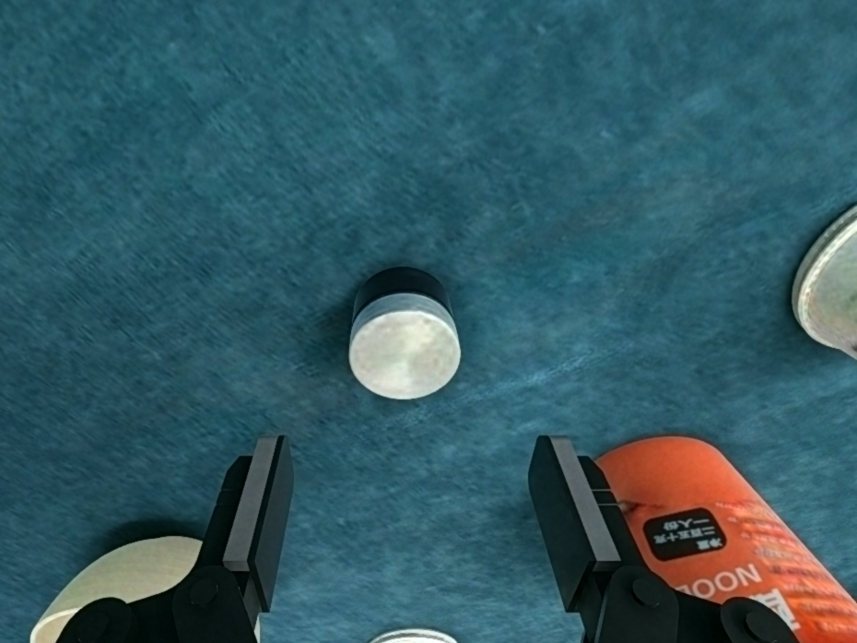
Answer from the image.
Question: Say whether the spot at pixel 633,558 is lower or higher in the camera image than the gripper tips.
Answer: lower

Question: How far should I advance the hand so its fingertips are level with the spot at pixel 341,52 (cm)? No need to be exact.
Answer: 8

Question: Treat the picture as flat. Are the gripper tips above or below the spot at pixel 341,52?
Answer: below

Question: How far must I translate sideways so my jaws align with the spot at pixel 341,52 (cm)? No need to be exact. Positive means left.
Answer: 2

